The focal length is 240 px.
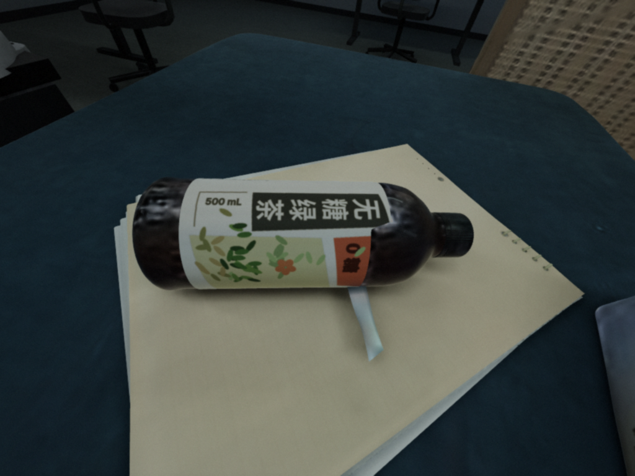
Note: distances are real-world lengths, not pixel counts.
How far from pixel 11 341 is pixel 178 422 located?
0.11 meters

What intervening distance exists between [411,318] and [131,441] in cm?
15.7

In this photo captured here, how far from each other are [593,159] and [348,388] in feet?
1.44

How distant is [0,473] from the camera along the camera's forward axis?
10.3 centimetres

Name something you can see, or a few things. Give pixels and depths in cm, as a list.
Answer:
- dark brown bottle (314, 235): 11.6 cm

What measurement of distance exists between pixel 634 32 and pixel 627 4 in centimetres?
5.4

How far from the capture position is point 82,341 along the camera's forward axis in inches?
5.36

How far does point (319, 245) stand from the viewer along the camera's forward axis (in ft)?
0.38

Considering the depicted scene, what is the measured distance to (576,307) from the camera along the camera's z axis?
17.7 centimetres

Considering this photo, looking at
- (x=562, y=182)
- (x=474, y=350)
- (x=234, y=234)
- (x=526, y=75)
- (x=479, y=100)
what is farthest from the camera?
(x=526, y=75)

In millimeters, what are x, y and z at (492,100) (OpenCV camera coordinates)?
(303, -238, 412)

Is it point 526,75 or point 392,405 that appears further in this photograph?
point 526,75

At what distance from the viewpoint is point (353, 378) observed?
0.428 feet

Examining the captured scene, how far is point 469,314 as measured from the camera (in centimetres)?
16.0

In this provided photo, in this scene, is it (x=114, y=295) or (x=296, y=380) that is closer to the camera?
(x=296, y=380)

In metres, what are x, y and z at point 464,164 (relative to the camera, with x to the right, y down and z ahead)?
(0.174, -0.087, 0.282)

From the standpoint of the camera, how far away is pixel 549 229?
0.23 m

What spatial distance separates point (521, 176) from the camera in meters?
0.28
